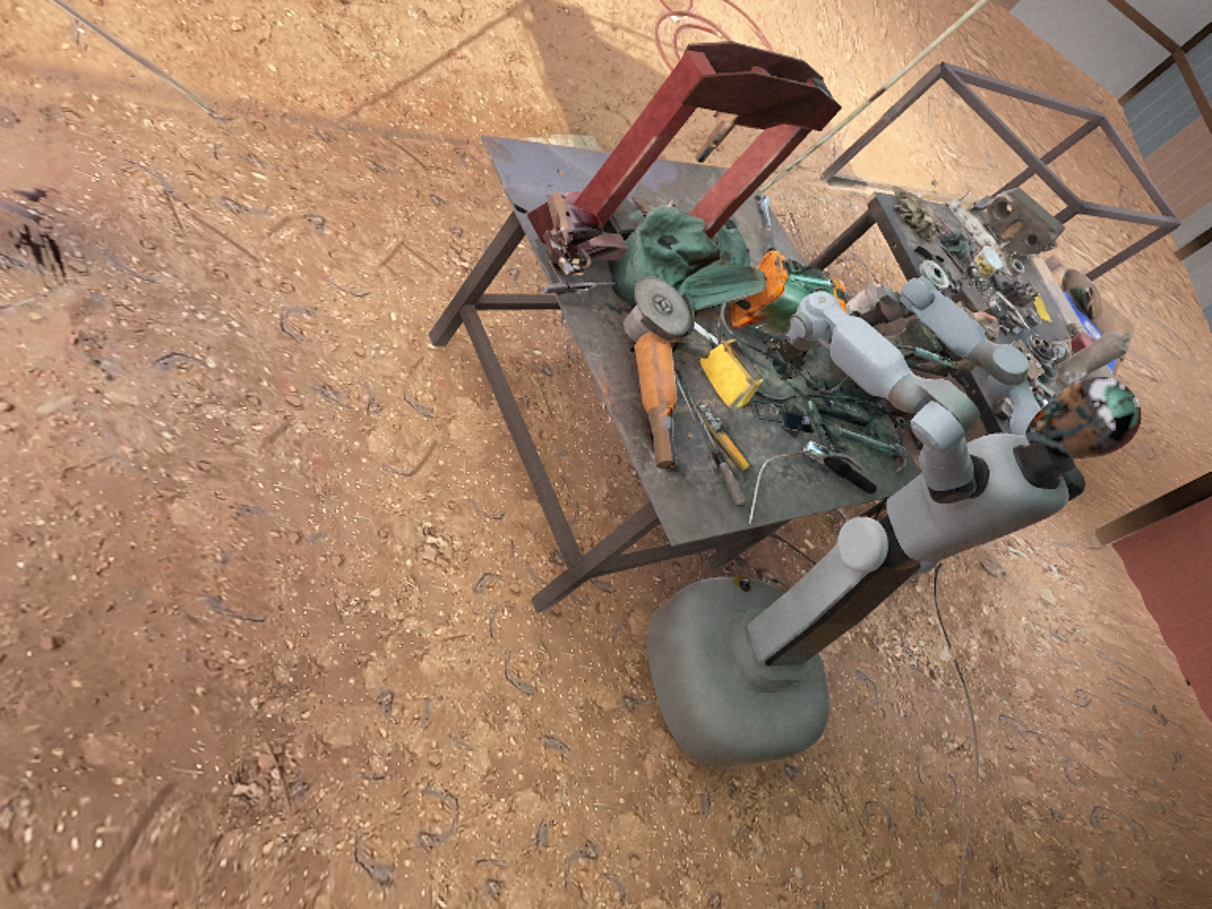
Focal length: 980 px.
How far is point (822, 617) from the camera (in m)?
2.672
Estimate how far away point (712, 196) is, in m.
2.675
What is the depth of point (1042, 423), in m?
2.203
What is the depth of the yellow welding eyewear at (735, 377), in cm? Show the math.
Actual span ~ 16.4 cm
Edge pixels: (714, 348), (750, 399)
Apparent span = sqrt((750 - 714)**2 + (399 - 348)**2) = 62 px
Distance from the camera = focal length * actual span / apparent span = 980 * 16.4 / 62 = 259.2 cm
